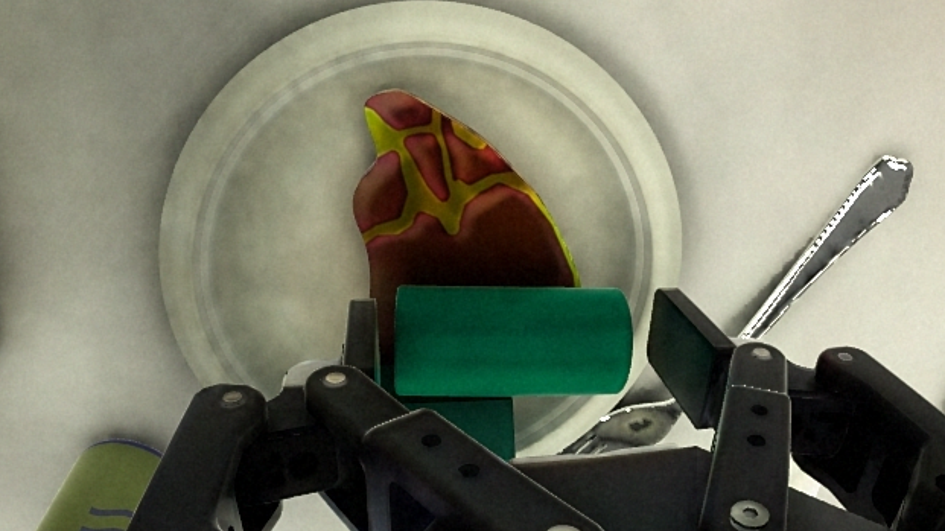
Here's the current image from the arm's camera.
A grasp on the green cylinder near (582, 327) requires a jaw opening of about 3 centimetres.
